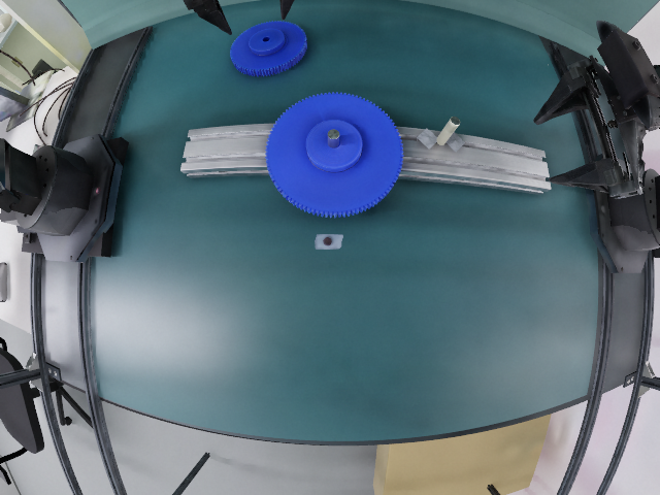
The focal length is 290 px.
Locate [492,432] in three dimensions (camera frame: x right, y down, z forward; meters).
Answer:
(0.581, 0.662, 0.754)

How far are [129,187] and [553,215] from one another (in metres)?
0.641

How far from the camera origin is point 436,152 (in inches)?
12.45

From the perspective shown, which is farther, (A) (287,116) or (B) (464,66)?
(B) (464,66)

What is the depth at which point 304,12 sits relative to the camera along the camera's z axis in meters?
0.384

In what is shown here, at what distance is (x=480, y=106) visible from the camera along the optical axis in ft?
1.168

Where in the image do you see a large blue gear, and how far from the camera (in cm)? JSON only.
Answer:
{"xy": [296, 158], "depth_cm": 29.6}

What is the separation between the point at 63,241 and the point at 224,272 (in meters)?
0.284

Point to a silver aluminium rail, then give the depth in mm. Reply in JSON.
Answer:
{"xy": [485, 159], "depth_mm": 315}

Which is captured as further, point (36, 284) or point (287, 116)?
point (36, 284)

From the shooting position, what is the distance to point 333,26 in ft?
1.239

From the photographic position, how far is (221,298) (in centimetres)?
33.2

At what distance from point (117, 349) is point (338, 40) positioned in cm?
58.8

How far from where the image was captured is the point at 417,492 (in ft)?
2.408

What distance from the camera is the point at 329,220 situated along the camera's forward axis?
340 millimetres

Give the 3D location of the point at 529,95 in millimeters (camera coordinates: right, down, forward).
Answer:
(345, -263, 359)

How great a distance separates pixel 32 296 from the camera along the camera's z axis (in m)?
0.317

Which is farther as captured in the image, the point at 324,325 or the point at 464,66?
the point at 464,66

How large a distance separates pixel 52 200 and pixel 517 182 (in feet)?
2.006
